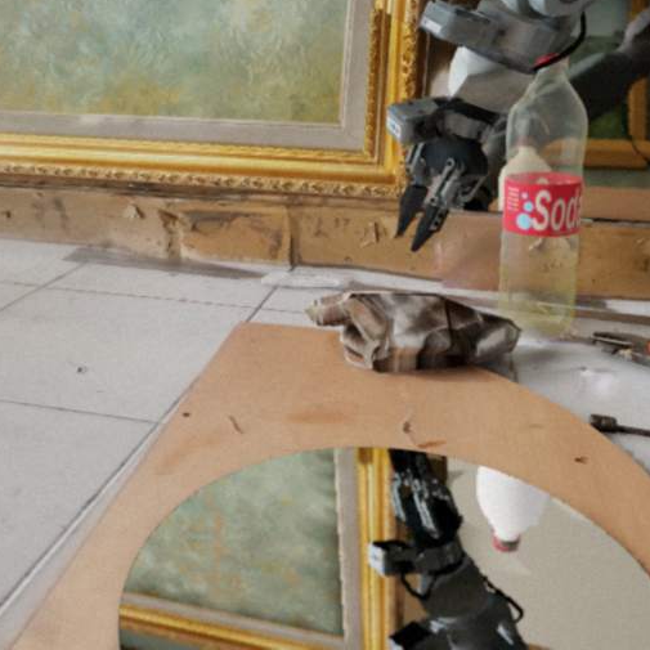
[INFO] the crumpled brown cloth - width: 7.8 centimeters
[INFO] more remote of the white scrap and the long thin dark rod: the white scrap
